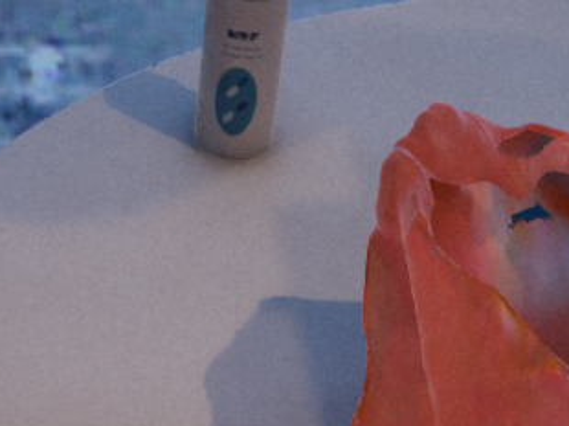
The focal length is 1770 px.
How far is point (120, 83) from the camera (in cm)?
96.7
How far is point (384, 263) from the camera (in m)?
0.674
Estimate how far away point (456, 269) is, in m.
0.605
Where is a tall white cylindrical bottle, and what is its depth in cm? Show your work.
Location: (230, 26)
Edges: (200, 74), (280, 82)
Span in pixels = sqrt((280 - 200)^2 + (82 - 74)^2) = 80 px
True span: about 4.1 cm
Distance = focal length * true span / span in pixels = 1770 * 4.1 / 80 = 90.7 cm
